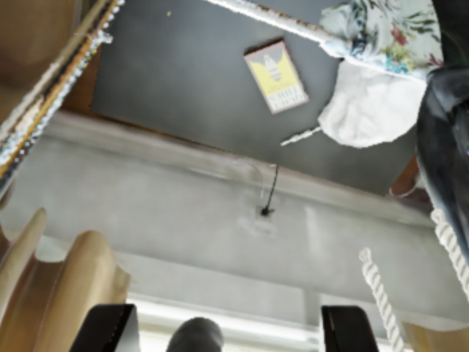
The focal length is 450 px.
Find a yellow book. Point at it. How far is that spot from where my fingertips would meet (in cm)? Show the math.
Where the fingertips would meet: at (227, 346), depth ≈ 8.0 cm
Yellow book: at (282, 83), depth ≈ 114.9 cm
Ahead = object depth - fingertip depth = 114.9 - 8.0 = 106.9 cm
Right of the fingertips ≈ 5.9 cm
Down from the fingertips ≈ -12.1 cm
Distance = √(ahead² + right² + down²) = √(106.9² + 5.9² + (-12.1)²) = 107.7 cm
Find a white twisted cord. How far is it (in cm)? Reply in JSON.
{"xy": [449, 240], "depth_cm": 41.1}
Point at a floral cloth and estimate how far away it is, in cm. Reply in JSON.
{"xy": [390, 2], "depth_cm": 75.1}
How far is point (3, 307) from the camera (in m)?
0.89
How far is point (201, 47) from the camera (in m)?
1.11
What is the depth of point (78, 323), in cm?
90.8
